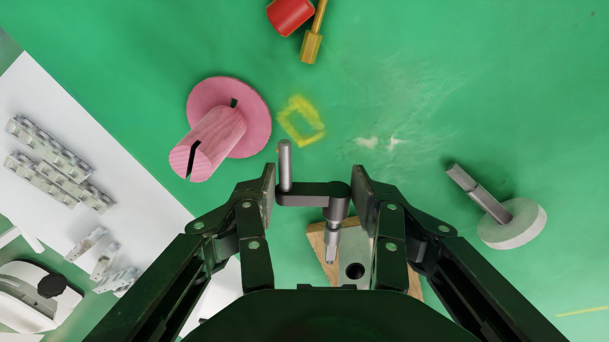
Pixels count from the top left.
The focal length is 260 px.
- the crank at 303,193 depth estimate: 159 mm
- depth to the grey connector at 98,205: 446 mm
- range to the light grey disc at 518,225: 196 mm
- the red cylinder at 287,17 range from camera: 153 mm
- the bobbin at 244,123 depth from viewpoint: 206 mm
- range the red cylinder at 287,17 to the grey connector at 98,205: 471 mm
